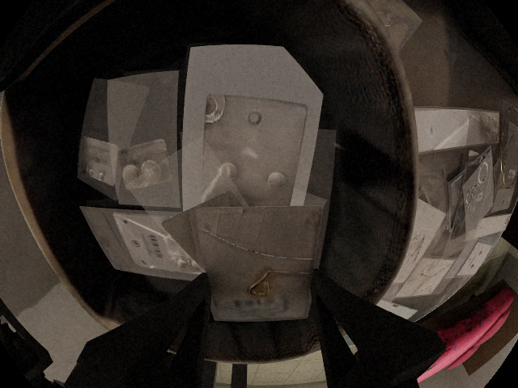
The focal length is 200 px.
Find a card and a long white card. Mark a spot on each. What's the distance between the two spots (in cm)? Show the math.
Card: at (278, 185), depth ≈ 8.4 cm
Long white card: at (451, 126), depth ≈ 10.7 cm
Offset across the image ≈ 15.6 cm
Depth offset = 10.7 − 8.4 = 2.3 cm
Distance = √(offset across the image² + depth offset²) = √(15.6² + 2.3²) = 15.8 cm
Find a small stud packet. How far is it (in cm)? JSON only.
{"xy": [98, 162], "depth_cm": 11.5}
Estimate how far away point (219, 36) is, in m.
0.091
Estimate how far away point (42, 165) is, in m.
0.089
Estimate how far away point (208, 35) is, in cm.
9.0
